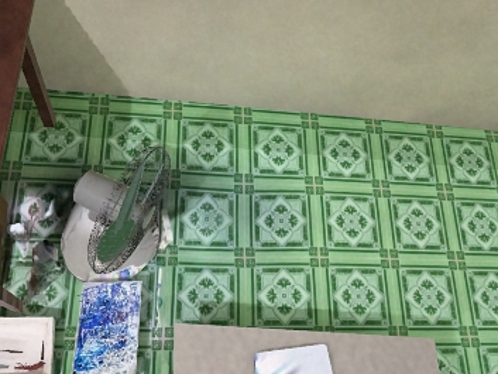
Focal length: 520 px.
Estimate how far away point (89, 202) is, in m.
1.579
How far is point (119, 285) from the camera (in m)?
1.819
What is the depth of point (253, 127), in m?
2.228
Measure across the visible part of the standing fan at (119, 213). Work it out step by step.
Physical size ~ 30.9 cm
Opposite edges: (74, 205), (157, 220)
Apparent size = sqrt((157 - 74)**2 + (220 - 205)**2) = 84 px
